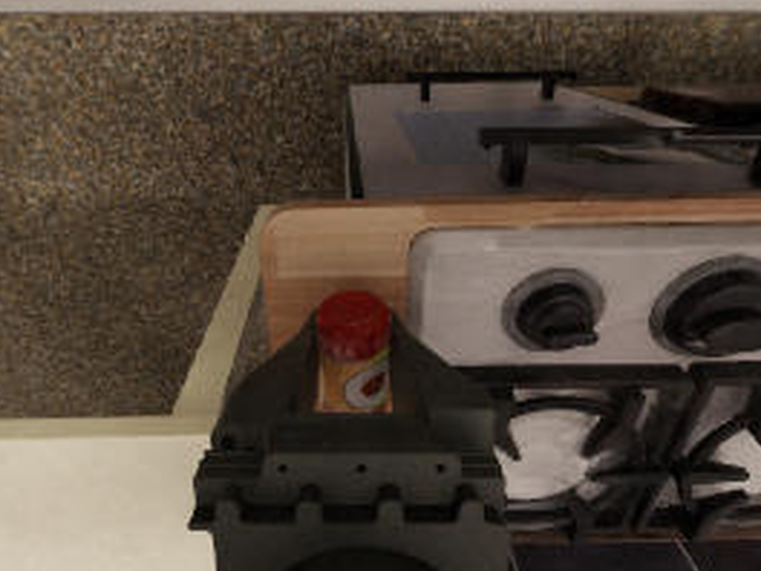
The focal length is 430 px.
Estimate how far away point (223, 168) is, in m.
0.734
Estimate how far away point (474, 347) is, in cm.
21.8
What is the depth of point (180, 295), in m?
0.850
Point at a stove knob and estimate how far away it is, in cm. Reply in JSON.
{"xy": [733, 304], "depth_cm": 19.4}
